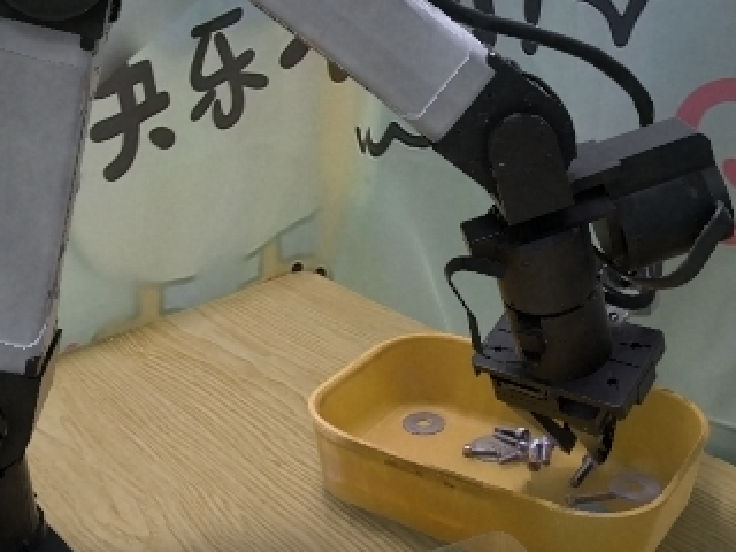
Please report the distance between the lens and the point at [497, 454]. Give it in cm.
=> 74.1 centimeters
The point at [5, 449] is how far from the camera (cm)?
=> 57.3 centimeters
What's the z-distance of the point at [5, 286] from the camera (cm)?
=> 54.5 centimeters
